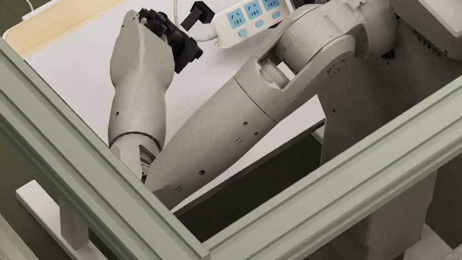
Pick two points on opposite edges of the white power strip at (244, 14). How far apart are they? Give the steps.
Physical span: about 7.3 cm
Edges: (238, 2), (255, 34)
Span in pixels = sqrt((255 - 238)^2 + (34 - 2)^2) = 36 px
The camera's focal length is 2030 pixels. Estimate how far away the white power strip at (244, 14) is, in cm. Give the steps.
Distance = focal length * physical span / span in pixels = 2030 * 7.3 / 36 = 411.6 cm
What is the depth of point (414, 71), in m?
3.537
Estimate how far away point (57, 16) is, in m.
4.315
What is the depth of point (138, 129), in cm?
363.7
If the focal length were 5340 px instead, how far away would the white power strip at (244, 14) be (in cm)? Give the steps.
Distance = focal length * physical span / span in pixels = 5340 * 7.3 / 36 = 1082.8 cm
